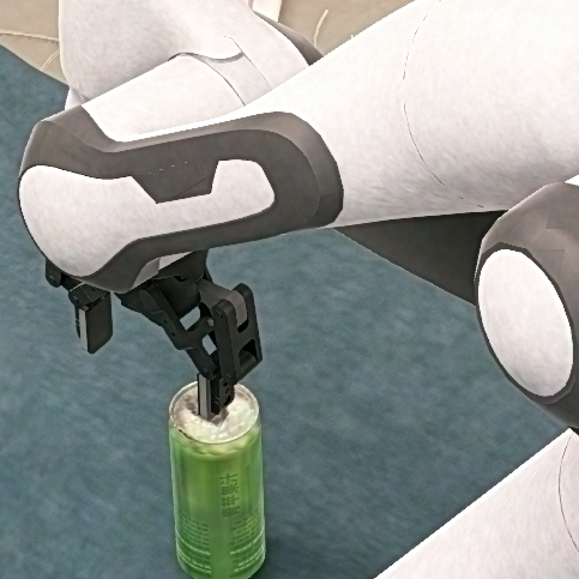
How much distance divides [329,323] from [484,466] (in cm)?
17.4

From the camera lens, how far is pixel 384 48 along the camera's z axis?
1641mm

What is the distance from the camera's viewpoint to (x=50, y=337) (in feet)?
7.99

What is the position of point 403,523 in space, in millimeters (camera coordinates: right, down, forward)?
(76, 155, 2306)

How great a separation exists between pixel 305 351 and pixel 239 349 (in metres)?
0.41

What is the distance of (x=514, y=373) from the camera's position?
1512 mm

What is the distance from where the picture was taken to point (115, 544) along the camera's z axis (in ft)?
7.53

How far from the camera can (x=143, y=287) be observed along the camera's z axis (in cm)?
203.4

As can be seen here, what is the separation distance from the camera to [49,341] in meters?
2.43

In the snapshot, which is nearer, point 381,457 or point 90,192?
point 90,192

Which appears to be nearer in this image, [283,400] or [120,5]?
[120,5]

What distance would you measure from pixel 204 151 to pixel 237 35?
0.516ft

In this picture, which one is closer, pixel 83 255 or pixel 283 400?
pixel 83 255

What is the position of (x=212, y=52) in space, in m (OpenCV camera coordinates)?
(-0.041, -0.126, 1.837)

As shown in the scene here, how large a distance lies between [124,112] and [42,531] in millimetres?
562

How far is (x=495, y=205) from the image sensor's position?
5.350 ft

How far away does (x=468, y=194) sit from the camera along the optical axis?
1626 mm

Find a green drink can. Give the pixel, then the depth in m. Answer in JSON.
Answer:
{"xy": [212, 502], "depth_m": 2.202}
